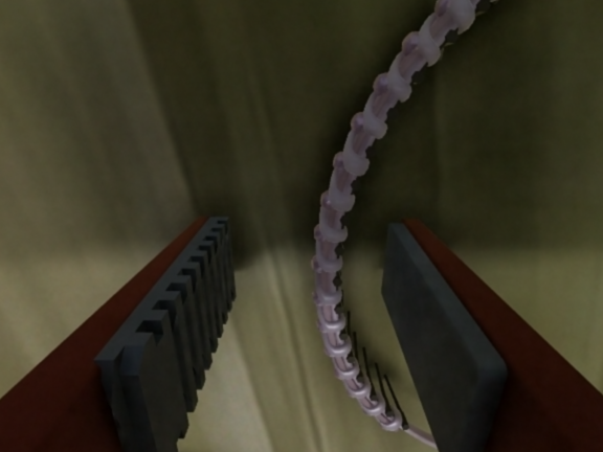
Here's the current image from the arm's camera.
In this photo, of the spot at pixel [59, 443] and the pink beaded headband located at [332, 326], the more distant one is the pink beaded headband located at [332, 326].
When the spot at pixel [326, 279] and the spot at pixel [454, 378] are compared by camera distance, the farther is the spot at pixel [326, 279].
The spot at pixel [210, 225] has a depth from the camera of 2.6 inches.
